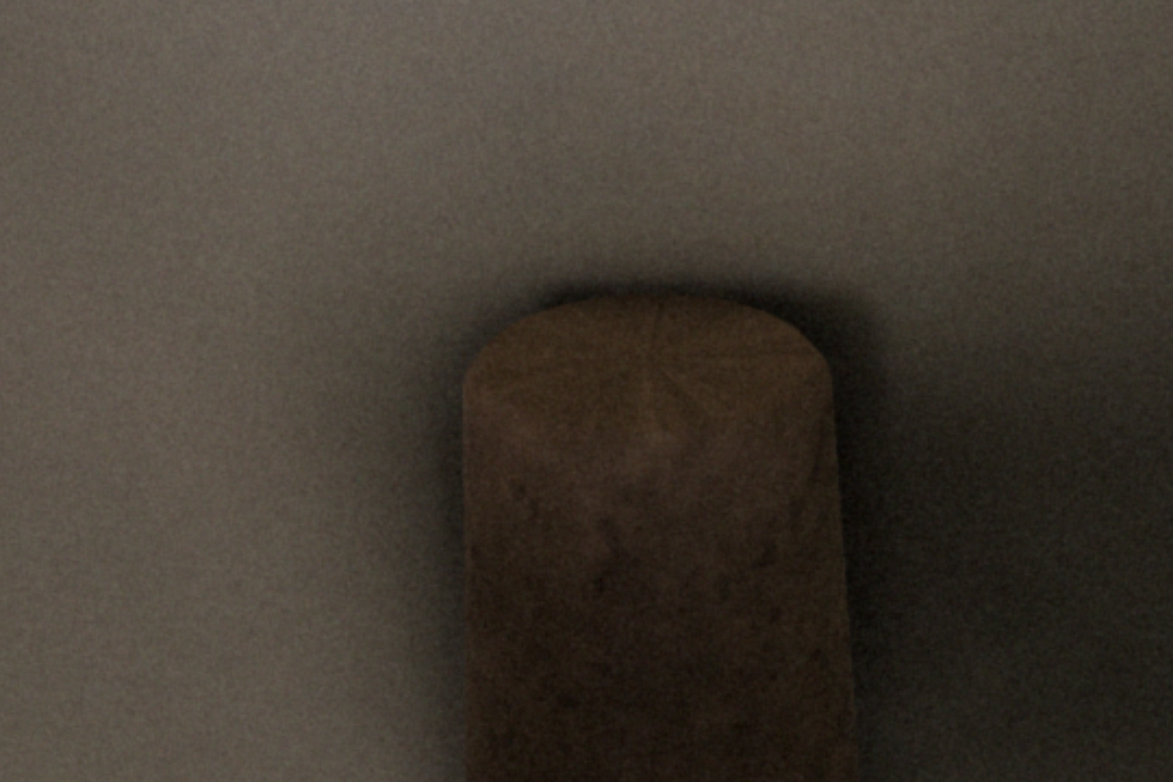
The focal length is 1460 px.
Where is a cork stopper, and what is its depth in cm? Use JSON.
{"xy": [650, 678], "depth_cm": 6.5}
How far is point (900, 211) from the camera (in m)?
0.071
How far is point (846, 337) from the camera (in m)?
0.075
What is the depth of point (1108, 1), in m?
0.065
